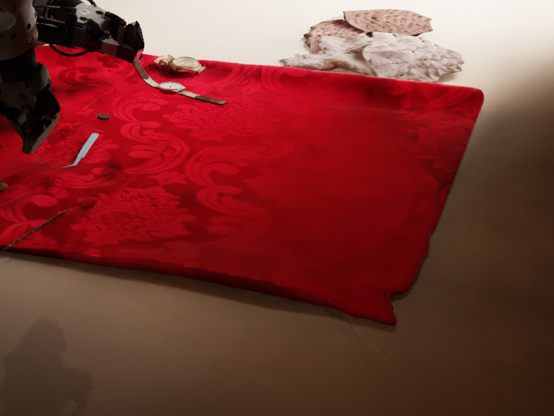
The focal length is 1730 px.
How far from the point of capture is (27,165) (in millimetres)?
2350

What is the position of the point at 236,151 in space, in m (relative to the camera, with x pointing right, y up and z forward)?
(-0.057, 0.079, 2.426)

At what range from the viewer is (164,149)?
7.933 ft

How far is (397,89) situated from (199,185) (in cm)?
46.3

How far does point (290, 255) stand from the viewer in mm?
2100

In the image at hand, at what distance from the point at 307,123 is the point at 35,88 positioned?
2.000 ft

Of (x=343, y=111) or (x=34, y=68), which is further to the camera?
(x=343, y=111)

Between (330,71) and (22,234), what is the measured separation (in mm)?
720

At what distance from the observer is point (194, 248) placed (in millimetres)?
2113

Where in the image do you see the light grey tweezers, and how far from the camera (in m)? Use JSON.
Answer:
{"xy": [90, 140], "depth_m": 2.434}

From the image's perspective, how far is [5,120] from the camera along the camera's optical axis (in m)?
2.512

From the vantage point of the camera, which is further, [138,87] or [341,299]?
[138,87]

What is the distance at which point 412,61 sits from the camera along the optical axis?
274.2 cm

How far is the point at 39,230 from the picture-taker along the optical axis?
2.154 metres

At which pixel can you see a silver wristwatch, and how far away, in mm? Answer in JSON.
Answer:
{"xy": [169, 88], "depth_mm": 2621}

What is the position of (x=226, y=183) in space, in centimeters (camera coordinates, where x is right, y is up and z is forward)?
(-6.8, 3.2, 231.7)

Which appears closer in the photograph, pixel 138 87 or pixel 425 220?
pixel 425 220

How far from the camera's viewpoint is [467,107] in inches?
102.06

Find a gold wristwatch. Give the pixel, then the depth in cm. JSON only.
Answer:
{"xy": [184, 63], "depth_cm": 270.9}

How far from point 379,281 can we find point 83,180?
0.479m
